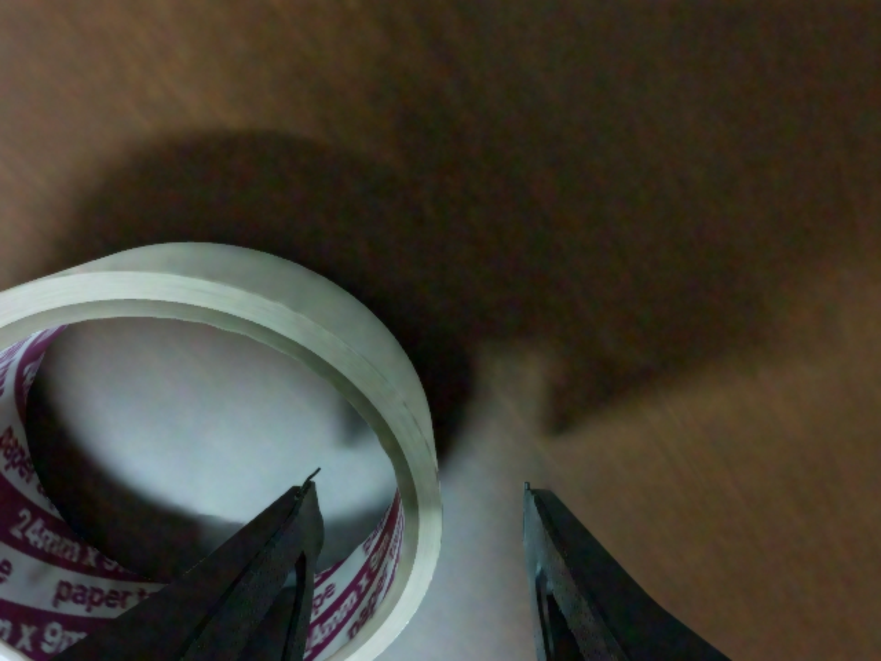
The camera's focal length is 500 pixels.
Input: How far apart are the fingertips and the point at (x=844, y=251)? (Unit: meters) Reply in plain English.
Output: The straight-line distance between the gripper tips and the point at (x=844, y=251) is 0.10 m.
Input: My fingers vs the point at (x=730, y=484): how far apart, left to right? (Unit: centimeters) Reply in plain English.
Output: In the left-right direction, the point at (x=730, y=484) is displaced from the claw by 7 cm right.
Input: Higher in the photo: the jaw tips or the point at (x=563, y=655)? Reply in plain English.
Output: The jaw tips are higher in the photo.
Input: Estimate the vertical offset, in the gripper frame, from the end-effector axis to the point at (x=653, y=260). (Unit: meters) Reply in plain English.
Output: The up/down move of the end effector in its own frame that lines it up with the point at (x=653, y=260) is 0.04 m up.
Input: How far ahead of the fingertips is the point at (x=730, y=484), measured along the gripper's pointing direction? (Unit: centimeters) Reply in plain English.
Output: The approach depth from the fingertips to the point at (x=730, y=484) is about 2 cm.
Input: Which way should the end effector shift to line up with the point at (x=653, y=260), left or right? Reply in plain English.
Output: To reach the point at (x=653, y=260), the hand has to go right.
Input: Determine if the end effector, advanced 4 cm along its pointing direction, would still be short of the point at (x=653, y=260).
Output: no
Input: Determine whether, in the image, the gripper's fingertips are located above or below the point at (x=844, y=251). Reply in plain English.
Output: In the image, the gripper's fingertips are below the point at (x=844, y=251).
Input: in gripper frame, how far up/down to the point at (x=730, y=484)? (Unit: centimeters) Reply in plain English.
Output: The up/down offset of the point at (x=730, y=484) from the tool axis, in the end effector's frame, is 1 cm down.
